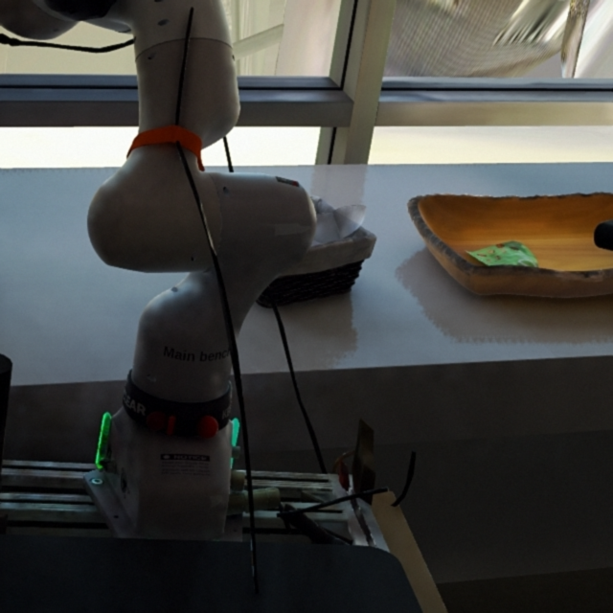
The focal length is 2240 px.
Give me the direct distance from the point at (519, 344) to the point at (462, 367). Answer in feet.
Answer: around 0.4 feet
Quick one: the point at (460, 331) nearer the lens than the point at (185, 361)? Reply YES or NO.
Answer: NO
What's the camera's distance to the point at (34, 44)? Answer in feet.
Answer: around 8.8 feet
How far apart are the point at (185, 361) and the point at (336, 225) in real space, point to point? Answer in feet.
Answer: around 2.2 feet
What is the depth value of the point at (336, 225)? Answer in feet.
Answer: around 10.1 feet
Tell me the distance between the camera and the point at (5, 311). Answer in feet.
Answer: around 9.4 feet
